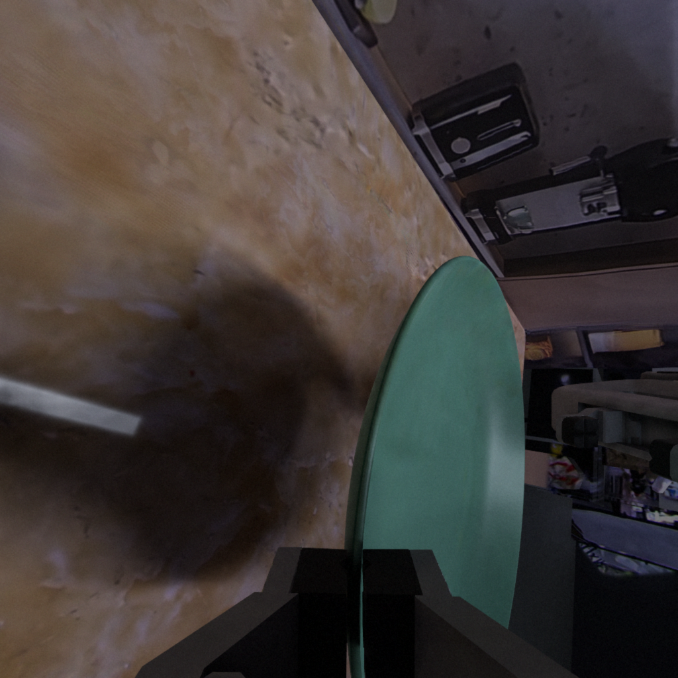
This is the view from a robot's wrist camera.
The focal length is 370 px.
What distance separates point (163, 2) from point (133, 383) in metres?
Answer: 0.206
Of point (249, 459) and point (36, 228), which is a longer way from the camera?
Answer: point (249, 459)
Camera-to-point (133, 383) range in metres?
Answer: 0.184
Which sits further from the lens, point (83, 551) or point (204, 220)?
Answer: point (204, 220)
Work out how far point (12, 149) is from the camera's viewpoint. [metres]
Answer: 0.151
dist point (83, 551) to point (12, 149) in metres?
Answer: 0.176
